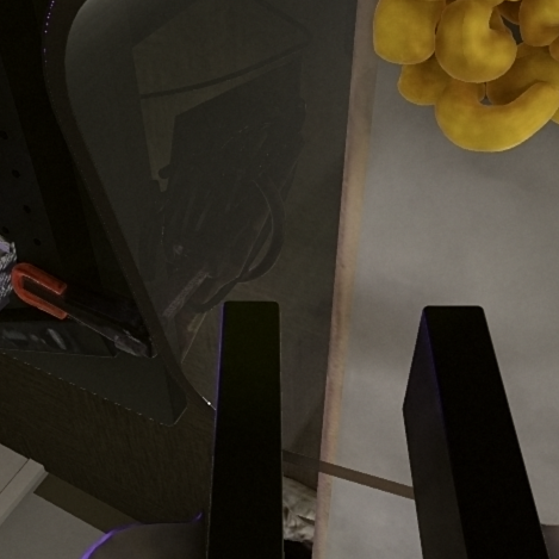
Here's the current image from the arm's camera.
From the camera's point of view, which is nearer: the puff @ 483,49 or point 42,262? the puff @ 483,49
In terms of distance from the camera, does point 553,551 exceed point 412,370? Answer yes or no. no
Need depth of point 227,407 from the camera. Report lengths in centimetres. 7.7 centimeters
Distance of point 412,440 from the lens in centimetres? 9.4 centimeters
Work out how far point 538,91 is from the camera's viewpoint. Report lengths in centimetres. 19.7 centimeters
